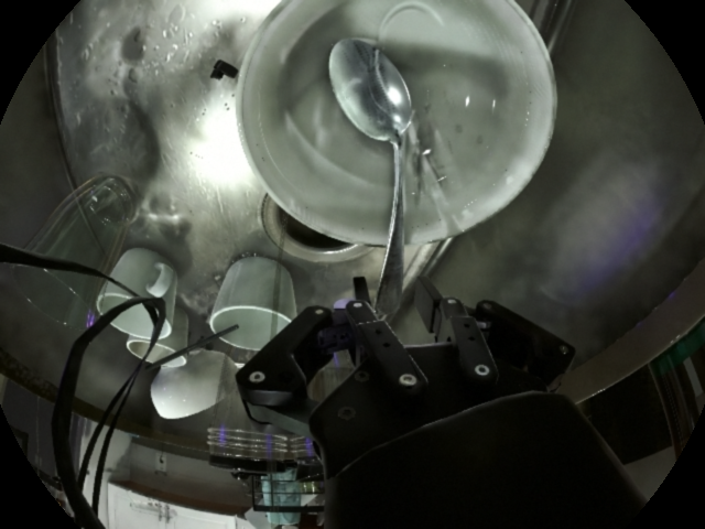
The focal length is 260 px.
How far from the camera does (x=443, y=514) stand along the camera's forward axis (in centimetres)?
2.3

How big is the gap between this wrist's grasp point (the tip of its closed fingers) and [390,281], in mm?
6

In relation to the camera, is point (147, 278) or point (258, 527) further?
point (258, 527)

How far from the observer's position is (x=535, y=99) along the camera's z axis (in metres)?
0.099

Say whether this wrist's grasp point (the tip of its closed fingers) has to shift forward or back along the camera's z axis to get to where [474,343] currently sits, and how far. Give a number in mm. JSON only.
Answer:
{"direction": "back", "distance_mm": 87}

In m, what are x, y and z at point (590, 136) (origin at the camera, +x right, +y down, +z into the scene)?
(0.146, -0.079, 0.098)

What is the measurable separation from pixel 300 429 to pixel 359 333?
0.140ft

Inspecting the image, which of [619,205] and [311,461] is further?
[311,461]

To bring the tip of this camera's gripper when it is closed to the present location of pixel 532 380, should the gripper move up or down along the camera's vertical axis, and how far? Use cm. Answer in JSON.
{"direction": "down", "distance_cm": 2.5}

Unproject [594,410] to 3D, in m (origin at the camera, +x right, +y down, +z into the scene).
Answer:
(0.251, 0.152, 0.156)

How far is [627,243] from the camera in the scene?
0.274 feet

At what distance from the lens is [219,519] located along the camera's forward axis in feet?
2.805

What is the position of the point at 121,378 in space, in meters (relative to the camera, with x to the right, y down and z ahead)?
(-0.335, 0.165, 0.248)

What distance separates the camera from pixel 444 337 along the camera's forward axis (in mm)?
110

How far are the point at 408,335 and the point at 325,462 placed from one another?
0.289m

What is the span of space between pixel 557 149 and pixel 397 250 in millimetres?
136

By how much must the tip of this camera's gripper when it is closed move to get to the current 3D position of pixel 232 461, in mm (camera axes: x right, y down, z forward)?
(-152, 192, 30)

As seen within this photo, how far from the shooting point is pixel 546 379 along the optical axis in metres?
0.077

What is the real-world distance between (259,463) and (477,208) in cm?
31.5

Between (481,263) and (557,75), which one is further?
(481,263)

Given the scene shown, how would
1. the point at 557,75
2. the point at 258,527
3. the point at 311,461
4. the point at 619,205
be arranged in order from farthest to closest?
the point at 258,527
the point at 311,461
the point at 557,75
the point at 619,205

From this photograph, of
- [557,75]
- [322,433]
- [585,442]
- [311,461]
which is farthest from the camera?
[311,461]

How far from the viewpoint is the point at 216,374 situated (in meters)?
0.316

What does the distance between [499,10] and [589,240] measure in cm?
13.3

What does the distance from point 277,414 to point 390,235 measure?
122mm

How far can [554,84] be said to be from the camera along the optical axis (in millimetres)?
78

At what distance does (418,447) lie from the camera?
0.036m
